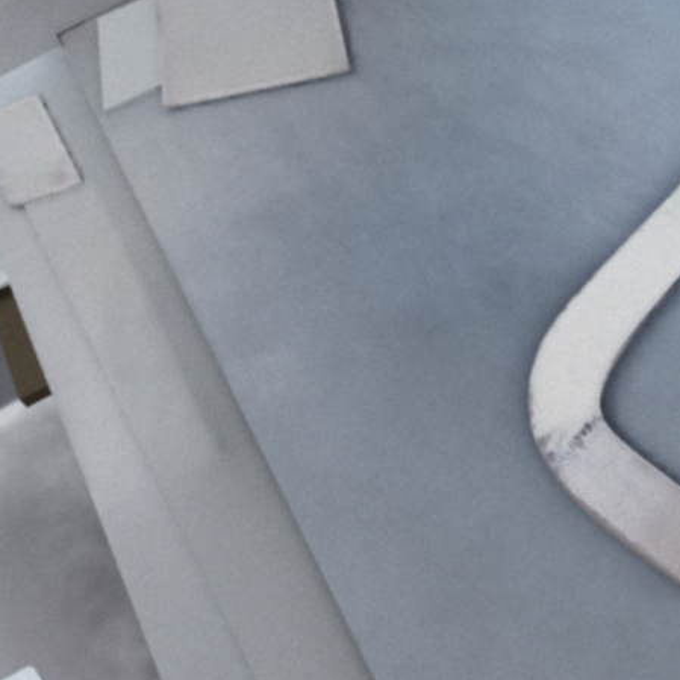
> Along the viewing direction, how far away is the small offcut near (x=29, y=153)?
About 107.1 cm
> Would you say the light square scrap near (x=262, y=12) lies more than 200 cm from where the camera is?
Nope
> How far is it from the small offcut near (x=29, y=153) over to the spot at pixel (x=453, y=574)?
About 62.9 cm
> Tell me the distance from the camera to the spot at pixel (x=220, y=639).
About 78.2 cm
